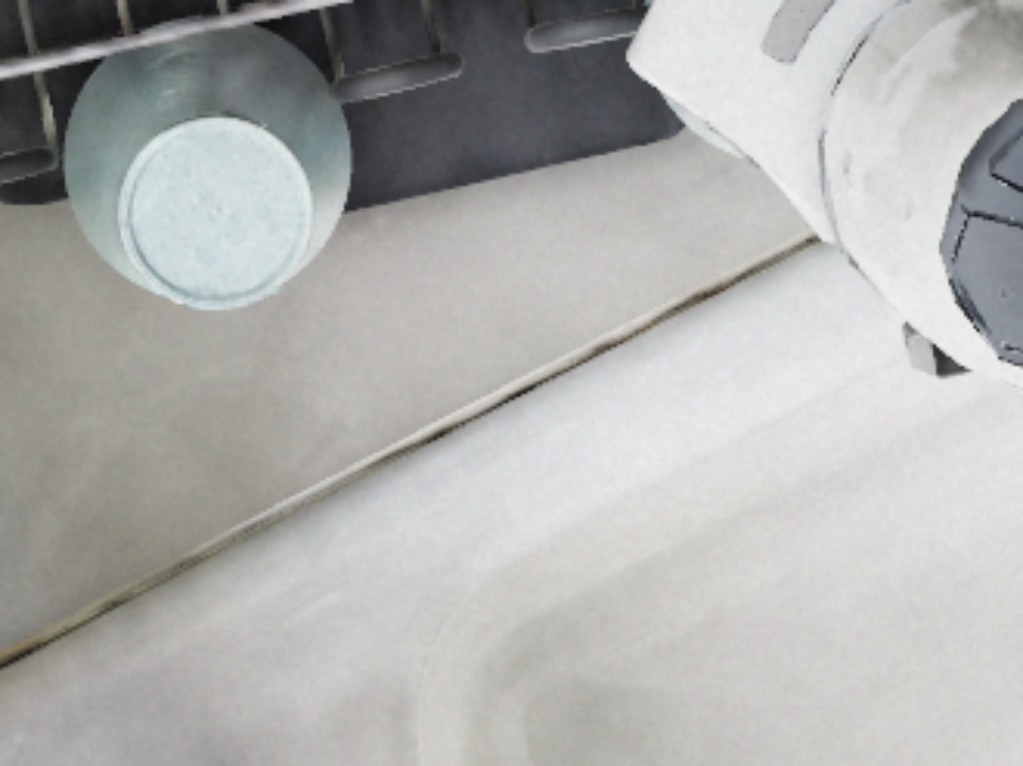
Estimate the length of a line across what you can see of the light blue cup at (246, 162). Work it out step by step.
True span ≈ 8.7 cm
Endpoints: (71, 207), (349, 137)
Span in the image = sqrt((349 - 71)^2 + (207 - 137)^2) = 287 px
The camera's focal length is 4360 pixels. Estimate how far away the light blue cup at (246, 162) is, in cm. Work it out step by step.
Distance = focal length * true span / span in the image = 4360 * 8.7 / 287 = 132.2 cm
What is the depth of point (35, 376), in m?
1.380
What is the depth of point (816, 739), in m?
1.534
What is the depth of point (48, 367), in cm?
138.0
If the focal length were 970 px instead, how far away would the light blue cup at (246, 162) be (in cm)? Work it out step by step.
Distance = focal length * true span / span in the image = 970 * 8.7 / 287 = 29.4 cm
